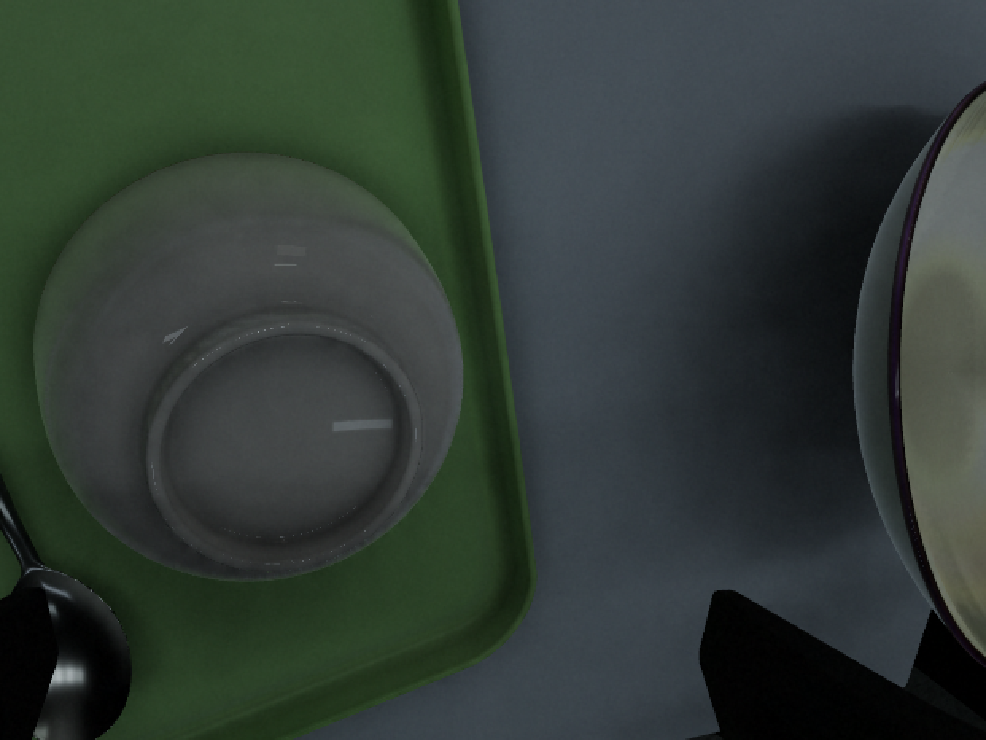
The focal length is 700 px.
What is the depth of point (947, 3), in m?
0.247
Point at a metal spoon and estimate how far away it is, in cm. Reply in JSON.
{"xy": [94, 667], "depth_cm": 21.7}
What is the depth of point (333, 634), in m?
0.251
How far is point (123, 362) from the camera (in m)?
0.144
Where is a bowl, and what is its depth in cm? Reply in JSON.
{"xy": [264, 328], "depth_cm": 13.8}
